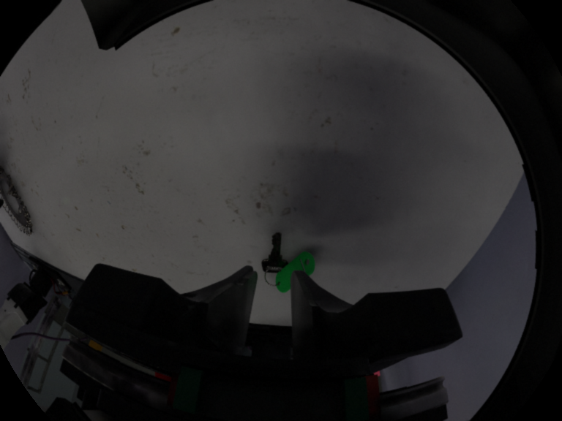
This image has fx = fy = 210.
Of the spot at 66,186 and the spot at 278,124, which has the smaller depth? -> spot at 278,124
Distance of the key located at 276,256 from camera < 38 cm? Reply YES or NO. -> YES
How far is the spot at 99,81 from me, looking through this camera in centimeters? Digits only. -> 9.4
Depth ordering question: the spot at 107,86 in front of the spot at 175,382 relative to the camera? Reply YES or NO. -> NO
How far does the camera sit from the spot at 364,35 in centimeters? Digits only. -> 8.3
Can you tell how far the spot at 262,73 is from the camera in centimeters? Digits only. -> 10.1
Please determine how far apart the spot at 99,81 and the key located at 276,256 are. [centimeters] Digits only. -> 20.5
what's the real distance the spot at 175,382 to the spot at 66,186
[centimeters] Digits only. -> 25.9
